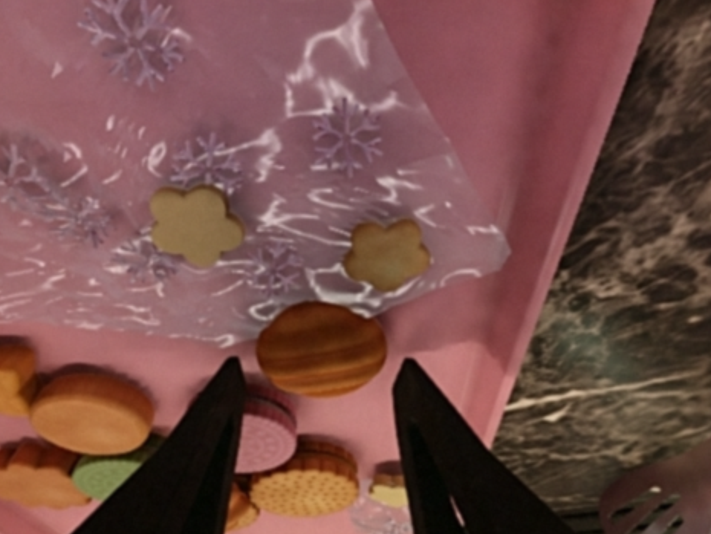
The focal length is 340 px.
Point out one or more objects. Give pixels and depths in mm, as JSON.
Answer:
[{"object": "round cookie", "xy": [66, 407], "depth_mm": 101}, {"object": "striped oval cookie", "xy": [306, 334], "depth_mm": 93}, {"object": "clear wrapper", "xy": [185, 110], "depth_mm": 59}, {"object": "small flower shaped cookie", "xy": [373, 247], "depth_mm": 81}]

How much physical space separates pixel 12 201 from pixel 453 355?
0.125 m

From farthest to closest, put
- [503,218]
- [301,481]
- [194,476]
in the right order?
[301,481] → [503,218] → [194,476]

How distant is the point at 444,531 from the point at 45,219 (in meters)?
0.116

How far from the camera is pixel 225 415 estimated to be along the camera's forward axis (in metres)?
0.084

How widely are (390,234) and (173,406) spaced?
0.103m

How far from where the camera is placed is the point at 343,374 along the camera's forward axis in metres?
0.104

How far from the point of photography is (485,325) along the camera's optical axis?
108 mm

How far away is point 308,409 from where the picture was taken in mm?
130

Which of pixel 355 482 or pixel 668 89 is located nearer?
pixel 668 89

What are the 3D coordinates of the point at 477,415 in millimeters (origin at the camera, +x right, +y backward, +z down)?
(42, -130, 51)

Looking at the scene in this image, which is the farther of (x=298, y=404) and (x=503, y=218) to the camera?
(x=298, y=404)

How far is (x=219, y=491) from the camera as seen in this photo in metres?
0.084

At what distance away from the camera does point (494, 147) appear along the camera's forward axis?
0.074m

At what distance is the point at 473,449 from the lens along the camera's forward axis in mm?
72

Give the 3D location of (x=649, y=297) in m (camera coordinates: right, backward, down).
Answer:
(0.089, -0.114, 0.008)

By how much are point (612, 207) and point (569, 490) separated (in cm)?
17.7

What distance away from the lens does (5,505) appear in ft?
0.496
